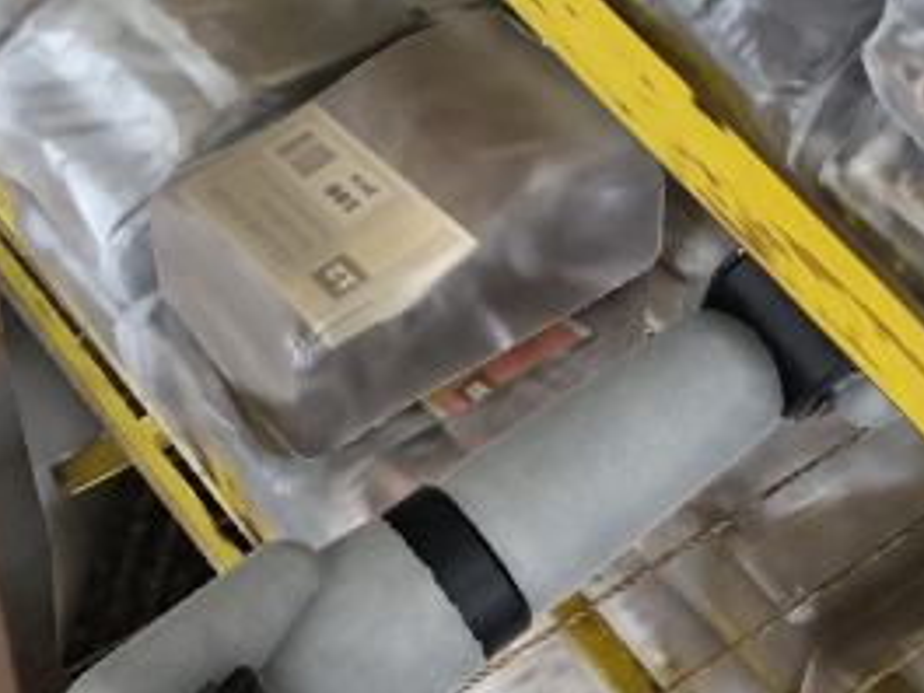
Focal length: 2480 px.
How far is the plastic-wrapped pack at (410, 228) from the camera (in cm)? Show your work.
True size ≈ 12.1 cm
Edges: (328, 88), (487, 360)
Apparent size = √((487 - 328)² + (360 - 88)²) = 315 px
Depth = focal length × true size / apparent size = 2480 × 12.1 / 315 = 95.3 cm
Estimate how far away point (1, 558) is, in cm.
167.7
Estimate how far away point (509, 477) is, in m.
0.854
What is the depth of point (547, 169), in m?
0.942
